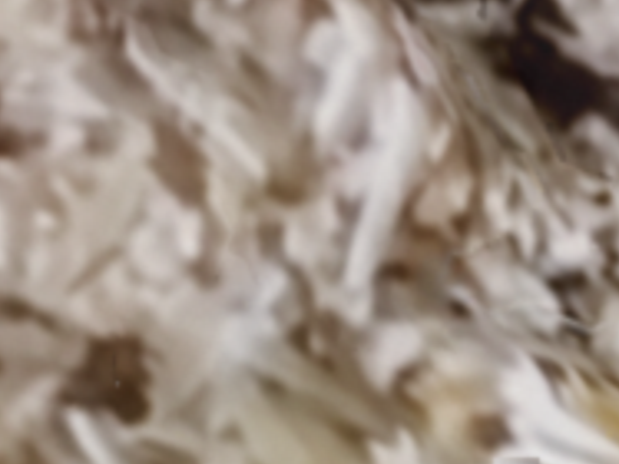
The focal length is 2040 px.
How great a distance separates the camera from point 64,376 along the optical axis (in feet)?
0.962

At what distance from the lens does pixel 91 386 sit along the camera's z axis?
293mm

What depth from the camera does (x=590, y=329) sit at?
0.324m

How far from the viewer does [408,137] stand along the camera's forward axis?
12.61 inches

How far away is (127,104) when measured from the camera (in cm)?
31.3

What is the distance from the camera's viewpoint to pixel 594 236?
0.331m

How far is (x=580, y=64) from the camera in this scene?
34.0 centimetres

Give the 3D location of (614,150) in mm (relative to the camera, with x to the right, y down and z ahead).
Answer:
(50, -13, 337)

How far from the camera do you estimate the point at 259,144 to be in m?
0.316

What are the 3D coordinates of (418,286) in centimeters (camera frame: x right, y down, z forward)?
(1.7, 0.9, 32.0)

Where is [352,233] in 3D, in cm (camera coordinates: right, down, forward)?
(0.7, 0.0, 31.6)

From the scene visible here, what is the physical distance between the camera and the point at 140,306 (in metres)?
0.304

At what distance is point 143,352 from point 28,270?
2.1 cm
